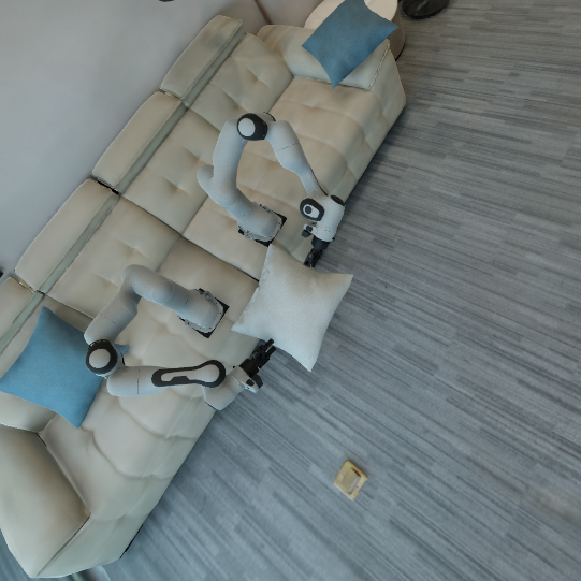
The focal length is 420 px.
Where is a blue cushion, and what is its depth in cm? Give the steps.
Location: (342, 29)
Edges: (320, 63), (373, 11)
Apparent size = sqrt((373 - 320)**2 + (63 - 11)**2) = 74 px
Physical size ~ 37.2 cm
Depth = focal length * physical size / apparent size = 420 * 37.2 / 74 = 211.1 cm
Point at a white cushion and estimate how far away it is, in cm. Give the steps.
Location: (285, 318)
Edges: (255, 288), (329, 322)
Apparent size = sqrt((329 - 255)**2 + (322 - 288)**2) = 81 px
Physical size ~ 36.6 cm
Depth = focal length * physical size / apparent size = 420 * 36.6 / 81 = 189.8 cm
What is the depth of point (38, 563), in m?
1.666
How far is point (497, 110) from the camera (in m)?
2.413
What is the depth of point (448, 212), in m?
2.239
